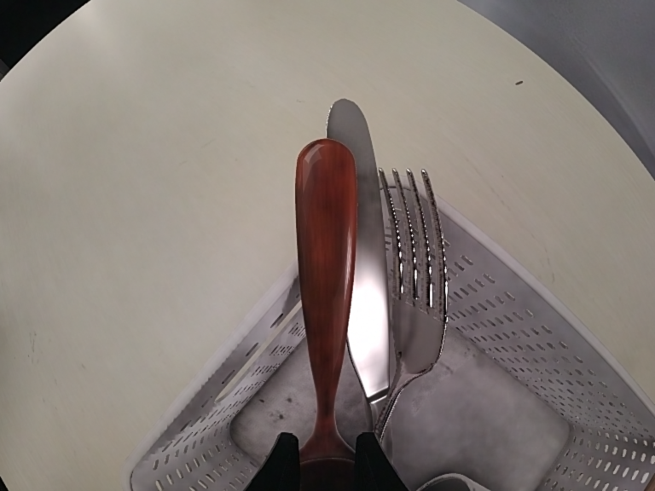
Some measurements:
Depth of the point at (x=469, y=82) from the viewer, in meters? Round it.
0.22 meters

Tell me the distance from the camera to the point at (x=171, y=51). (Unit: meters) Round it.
0.24 meters

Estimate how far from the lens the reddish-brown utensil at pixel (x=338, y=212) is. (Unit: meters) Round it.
0.08 meters

